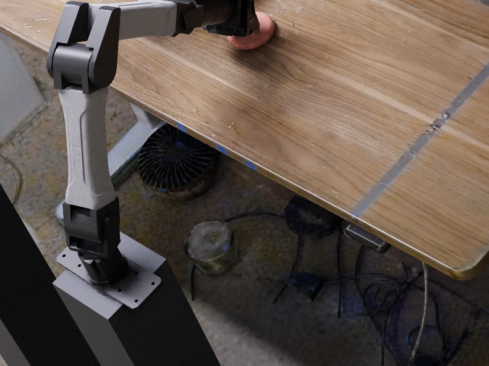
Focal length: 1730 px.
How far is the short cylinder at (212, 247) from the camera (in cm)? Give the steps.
Physical size ≈ 12.6 cm
Edge pixels: (200, 222), (225, 272)
Size in the image = √((225 − 200)² + (272 − 222)²) = 56 px
Depth = focal length × physical size ÷ size in the image = 1730 × 12.6 ÷ 56 = 389.2 cm
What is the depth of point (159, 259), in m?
2.810
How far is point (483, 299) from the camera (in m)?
3.629
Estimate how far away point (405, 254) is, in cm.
377.2
